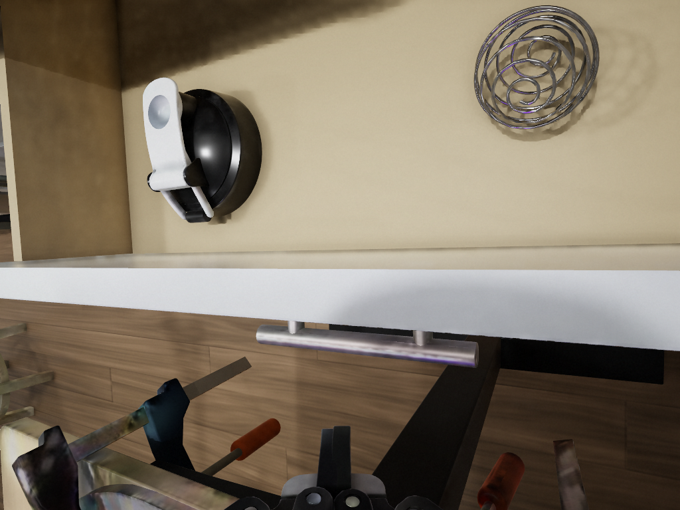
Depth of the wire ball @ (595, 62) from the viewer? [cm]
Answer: 16.7 cm
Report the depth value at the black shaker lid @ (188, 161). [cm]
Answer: 26.8 cm
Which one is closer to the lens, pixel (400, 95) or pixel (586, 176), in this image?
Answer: pixel (586, 176)
